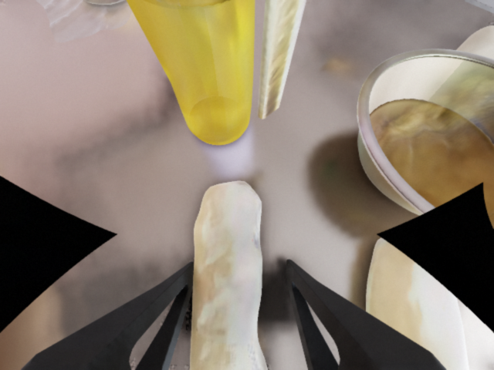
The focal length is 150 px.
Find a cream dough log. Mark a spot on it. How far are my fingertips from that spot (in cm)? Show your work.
Where the fingertips would meet: pixel (240, 267), depth: about 11.5 cm
Cream dough log: pixel (225, 244), depth: about 9.9 cm
Forward = object depth - fingertip depth = 9.9 - 11.5 = -1.6 cm
Right of the fingertips: about -0.9 cm
Down from the fingertips: about -2.4 cm
Distance = sqrt(forward^2 + right^2 + down^2) = sqrt((-1.6)^2 + (-0.9)^2 + (-2.4)^2) = 3.0 cm
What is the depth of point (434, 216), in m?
0.012
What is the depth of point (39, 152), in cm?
15.0
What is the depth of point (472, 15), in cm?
22.8
